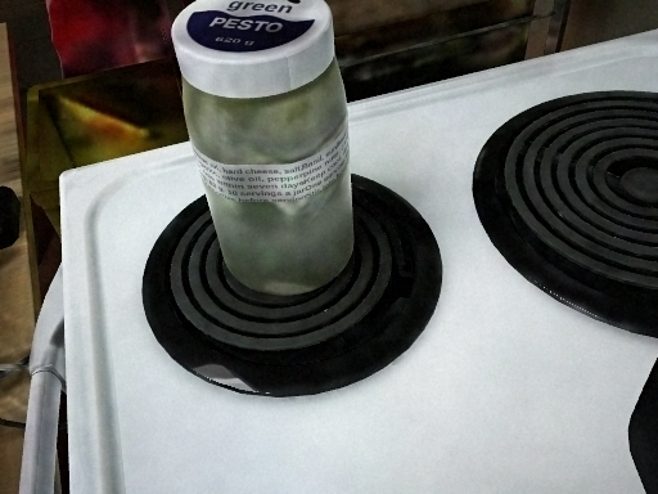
### Tell me the distance between the camera and the green pesto jar located at (x=289, y=166). (in cm) A rough figure will do. Tell me briefly.
30 cm.

### Camera distance of the spot at pixel (x=345, y=266)? (in cm) A rough figure will do. Tell me briefly.
About 39 cm.

### How much depth separates the spot at pixel (x=374, y=483) from the spot at pixel (x=19, y=367)? (in cm) A rough figure will do. Tell me briefly.
About 22 cm further away.

### Say which is nearer to the lens: the spot at pixel (x=262, y=68) or the spot at pixel (x=270, y=212). Tell me briefly.
Looks like the spot at pixel (x=262, y=68).

